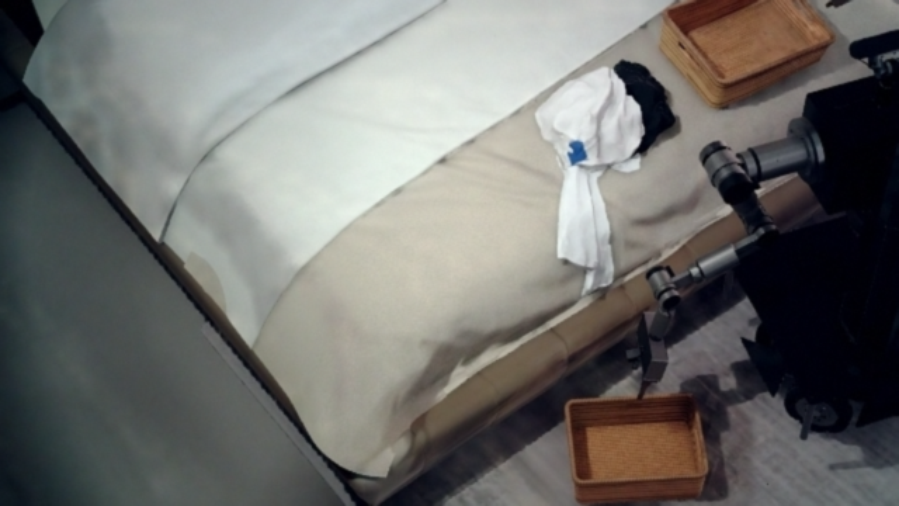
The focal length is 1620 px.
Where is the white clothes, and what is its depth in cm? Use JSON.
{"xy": [585, 114], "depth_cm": 414.9}
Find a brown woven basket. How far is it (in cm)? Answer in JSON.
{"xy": [780, 40], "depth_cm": 443.5}
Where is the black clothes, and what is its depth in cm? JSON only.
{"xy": [644, 96], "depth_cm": 424.6}
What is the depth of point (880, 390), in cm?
397.2
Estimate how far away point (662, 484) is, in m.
4.020
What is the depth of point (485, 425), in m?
4.083
